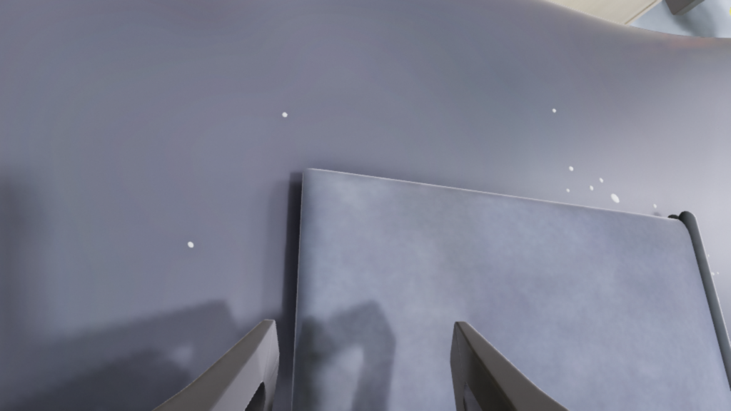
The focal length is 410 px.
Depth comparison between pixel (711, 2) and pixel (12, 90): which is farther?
My answer is pixel (711, 2).
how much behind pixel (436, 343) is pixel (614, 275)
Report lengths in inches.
Something like 1.5 in.
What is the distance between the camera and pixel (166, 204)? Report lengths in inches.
Somewhere near 5.3 in.
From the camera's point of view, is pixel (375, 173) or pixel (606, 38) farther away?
Pixel (606, 38).
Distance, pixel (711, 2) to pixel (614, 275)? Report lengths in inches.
roughly 65.9 in
